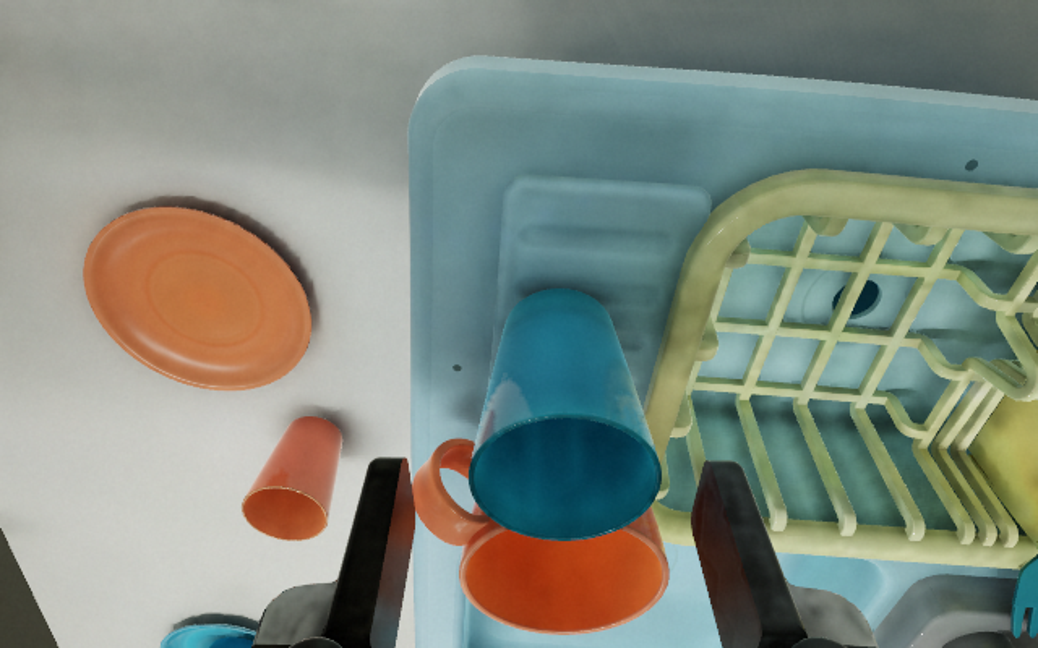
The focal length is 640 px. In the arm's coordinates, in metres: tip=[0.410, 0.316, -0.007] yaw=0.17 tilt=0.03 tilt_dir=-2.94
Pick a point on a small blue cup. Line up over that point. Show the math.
Small blue cup: at (563, 478)
Where the gripper would land: (549, 334)
Error right in the picture ≈ 0.004 m
Error up in the picture ≈ -0.019 m
Picture right, in the arm's axes = (cos(yaw), sin(yaw)) = (cos(0.17), sin(0.17)) = (0.986, 0.169)
Picture up, in the arm's axes = (-sin(yaw), cos(yaw)) = (-0.169, 0.986)
Move = error right * picture right + error up * picture up = 0.004 * (0.986, 0.169) + (-0.019) * (-0.169, 0.986) = (0.007, -0.018) m
Goal = tip + move = (0.410, 0.316) + (0.007, -0.018) = (0.417, 0.298) m
Distance to move = sqrt(0.007^2 + (-0.018)^2) = 0.019 m
Lined up before the move (within 0.02 m)? 0.019 < 0.02, so yes
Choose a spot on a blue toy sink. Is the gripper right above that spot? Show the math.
Blue toy sink: at (615, 229)
Where the gripper would land: (549, 334)
Error right in the picture ≈ 0.016 m
Error up in the picture ≈ 0.031 m
Picture right, in the arm's axes = (cos(yaw), sin(yaw)) = (cos(0.17), sin(0.17)) = (0.986, 0.169)
Picture up, in the arm's axes = (-sin(yaw), cos(yaw)) = (-0.169, 0.986)
Move = error right * picture right + error up * picture up = 0.016 * (0.986, 0.169) + 0.031 * (-0.169, 0.986) = (0.011, 0.033) m
Goal = tip + move = (0.410, 0.316) + (0.011, 0.033) = (0.421, 0.349) m
Distance to move = sqrt(0.011^2 + 0.033^2) = 0.035 m
Lined up (within 0.02 m)? 0.035 >= 0.02, so no
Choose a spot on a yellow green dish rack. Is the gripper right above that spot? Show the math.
Yellow green dish rack: at (951, 201)
Where the gripper would land: (549, 334)
Error right in the picture ≈ 0.091 m
Error up in the picture ≈ 0.042 m
Picture right, in the arm's axes = (cos(yaw), sin(yaw)) = (cos(0.17), sin(0.17)) = (0.986, 0.169)
Picture up, in the arm's axes = (-sin(yaw), cos(yaw)) = (-0.169, 0.986)
Move = error right * picture right + error up * picture up = 0.091 * (0.986, 0.169) + 0.042 * (-0.169, 0.986) = (0.083, 0.057) m
Goal = tip + move = (0.410, 0.316) + (0.083, 0.057) = (0.493, 0.373) m
Distance to move = sqrt(0.083^2 + 0.057^2) = 0.101 m
Lined up (within 0.02 m)? 0.101 >= 0.02, so no
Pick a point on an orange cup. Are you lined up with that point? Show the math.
Orange cup: at (295, 494)
Where the gripper would land: (549, 334)
Error right in the picture ≈ -0.128 m
Error up in the picture ≈ -0.166 m
Picture right, in the arm's axes = (cos(yaw), sin(yaw)) = (cos(0.17), sin(0.17)) = (0.986, 0.169)
Picture up, in the arm's axes = (-sin(yaw), cos(yaw)) = (-0.169, 0.986)
Move = error right * picture right + error up * picture up = -0.128 * (0.986, 0.169) + (-0.166) * (-0.169, 0.986) = (-0.098, -0.185) m
Goal = tip + move = (0.410, 0.316) + (-0.098, -0.185) = (0.312, 0.131) m
Distance to move = sqrt((-0.098)^2 + (-0.185)^2) = 0.209 m
Lined up (within 0.02 m)? 0.209 >= 0.02, so no
